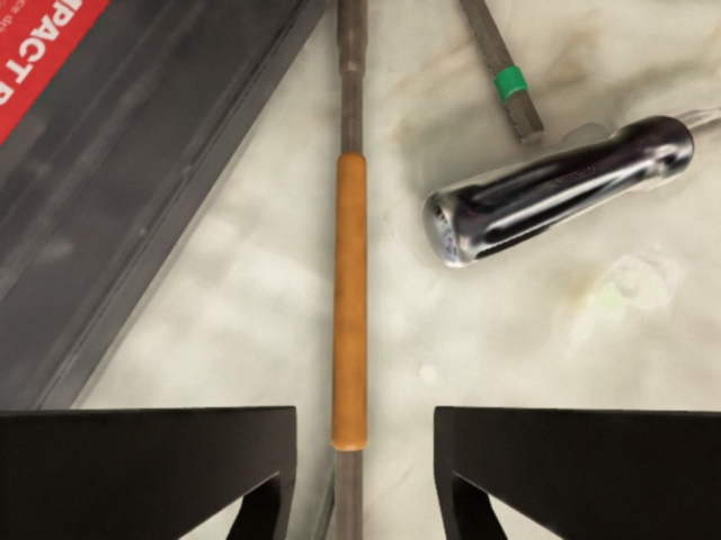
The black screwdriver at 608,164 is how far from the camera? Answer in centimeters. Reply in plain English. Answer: Approximately 11.6 centimetres.
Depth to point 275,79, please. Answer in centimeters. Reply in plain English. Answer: Roughly 14.2 centimetres.
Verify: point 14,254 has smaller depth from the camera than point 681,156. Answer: Yep.
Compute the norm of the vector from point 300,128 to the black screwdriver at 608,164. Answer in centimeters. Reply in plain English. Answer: I'd say 10.9 centimetres.
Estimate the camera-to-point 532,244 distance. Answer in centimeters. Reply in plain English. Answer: Depth: 13.4 centimetres.
